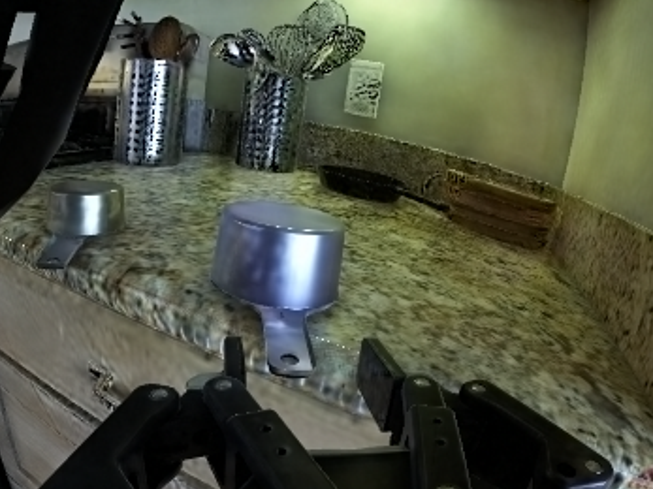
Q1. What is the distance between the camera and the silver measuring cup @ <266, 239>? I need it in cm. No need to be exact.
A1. I'd say 23 cm.

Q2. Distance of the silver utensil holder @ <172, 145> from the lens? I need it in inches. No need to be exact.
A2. Its depth is about 25 in.

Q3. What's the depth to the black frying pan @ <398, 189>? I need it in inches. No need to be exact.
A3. Close to 25 in.

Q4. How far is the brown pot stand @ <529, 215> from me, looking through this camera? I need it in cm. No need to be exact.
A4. I'd estimate 59 cm.

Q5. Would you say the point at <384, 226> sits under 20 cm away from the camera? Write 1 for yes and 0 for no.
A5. 0

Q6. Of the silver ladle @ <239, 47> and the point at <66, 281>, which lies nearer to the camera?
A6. Pretty sure it's the point at <66, 281>.

